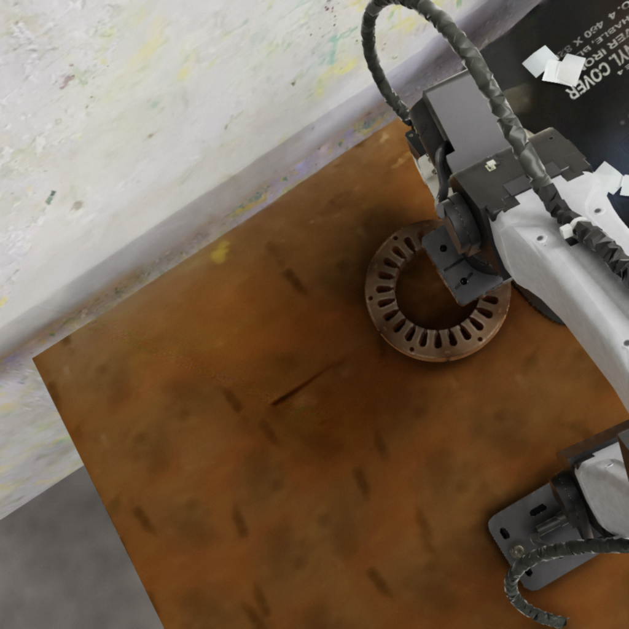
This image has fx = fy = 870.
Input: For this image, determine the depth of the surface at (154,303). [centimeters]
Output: Roughly 85.0cm.
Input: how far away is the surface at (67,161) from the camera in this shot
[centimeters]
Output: Around 73.3cm.
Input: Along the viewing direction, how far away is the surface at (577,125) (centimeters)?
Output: 81.3cm, roughly.
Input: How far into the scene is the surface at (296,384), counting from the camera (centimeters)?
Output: Maybe 81.1cm.
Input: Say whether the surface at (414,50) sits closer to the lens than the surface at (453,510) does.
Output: no
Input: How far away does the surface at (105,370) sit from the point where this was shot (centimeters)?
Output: Looks like 84.5cm.
